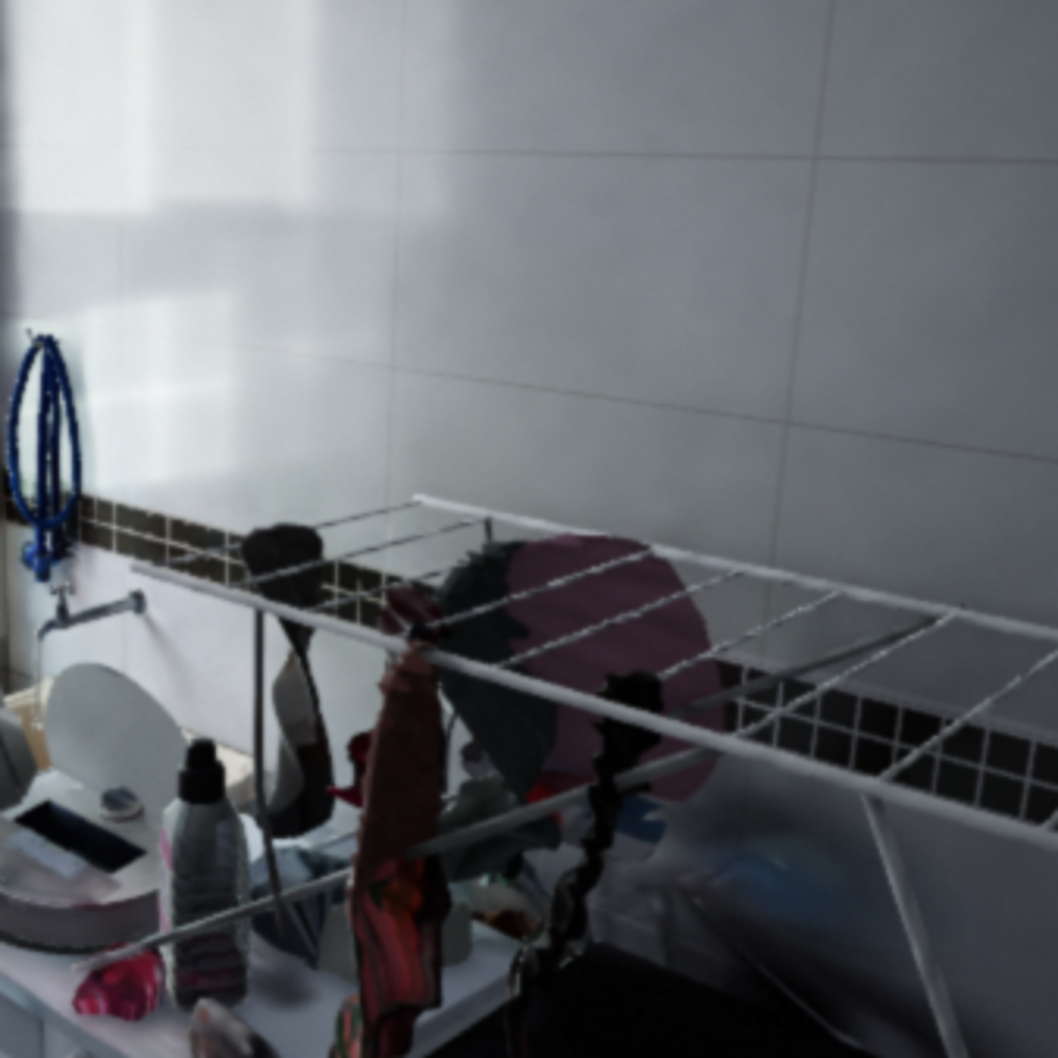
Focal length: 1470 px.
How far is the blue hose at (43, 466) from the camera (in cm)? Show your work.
Actual size ≈ 43.8 cm
Opposite edges: (43, 335), (43, 581)
Apparent size = 581 - 335 = 246 px
Distance = focal length · actual size / apparent size = 1470 · 43.8 / 246 = 261.7 cm
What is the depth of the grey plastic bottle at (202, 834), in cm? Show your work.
Actual size ≈ 10.8 cm
Opposite edges: (159, 834), (246, 834)
Apparent size = 246 - 159 = 87 px
Distance = focal length · actual size / apparent size = 1470 · 10.8 / 87 = 182.5 cm
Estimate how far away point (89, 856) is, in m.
2.10
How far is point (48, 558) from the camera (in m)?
2.65
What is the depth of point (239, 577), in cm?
238.6
